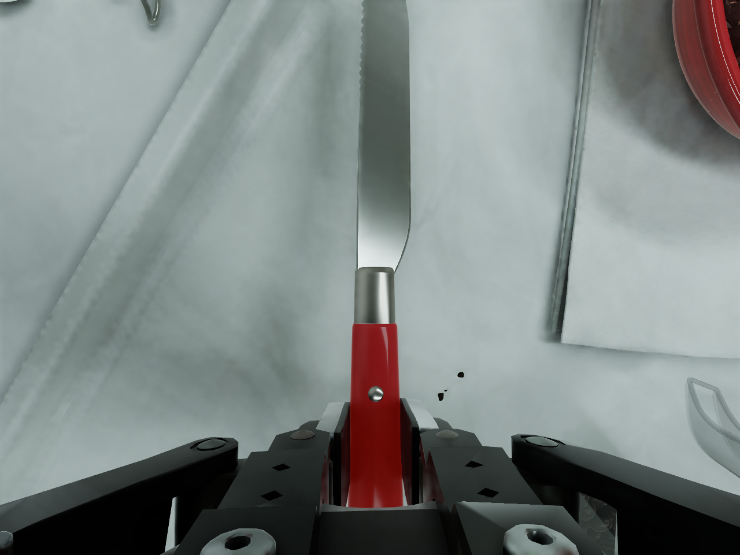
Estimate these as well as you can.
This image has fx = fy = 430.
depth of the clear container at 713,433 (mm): 158
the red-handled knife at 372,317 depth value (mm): 131
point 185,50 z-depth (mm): 183
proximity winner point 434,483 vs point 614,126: point 434,483
